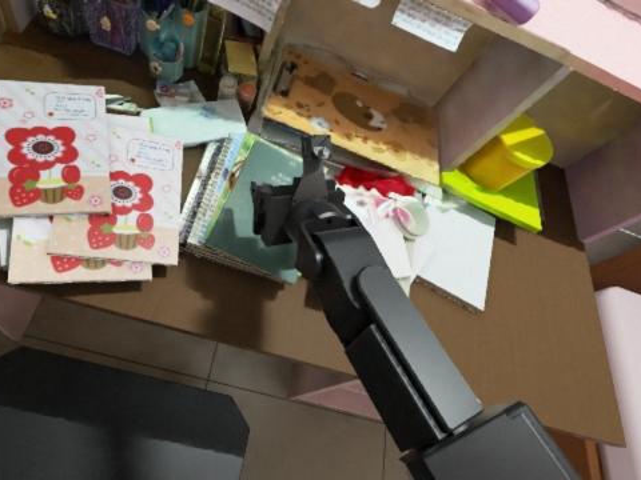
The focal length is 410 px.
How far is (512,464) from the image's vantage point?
311 mm

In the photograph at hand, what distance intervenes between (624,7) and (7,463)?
4.552ft

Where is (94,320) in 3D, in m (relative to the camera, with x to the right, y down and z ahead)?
(-0.664, 0.237, 1.137)

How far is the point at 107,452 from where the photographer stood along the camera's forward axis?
0.825 m

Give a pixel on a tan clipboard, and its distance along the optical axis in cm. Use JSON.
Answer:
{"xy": [375, 134], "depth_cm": 75.4}

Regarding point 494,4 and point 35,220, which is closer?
point 35,220

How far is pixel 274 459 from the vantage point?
1.178m

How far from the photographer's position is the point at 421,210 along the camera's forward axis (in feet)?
2.396

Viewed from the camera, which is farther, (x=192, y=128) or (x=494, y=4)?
(x=192, y=128)

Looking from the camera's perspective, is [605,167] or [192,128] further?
[605,167]

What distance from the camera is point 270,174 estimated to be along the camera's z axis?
0.640 metres

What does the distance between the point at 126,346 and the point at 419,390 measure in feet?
3.455

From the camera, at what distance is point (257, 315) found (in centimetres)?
59.4

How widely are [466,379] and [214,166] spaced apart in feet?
1.762

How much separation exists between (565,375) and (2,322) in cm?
119.3

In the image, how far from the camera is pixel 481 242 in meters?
0.814

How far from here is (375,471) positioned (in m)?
1.281

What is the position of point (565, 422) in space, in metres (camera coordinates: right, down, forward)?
(0.408, 0.306, 0.729)
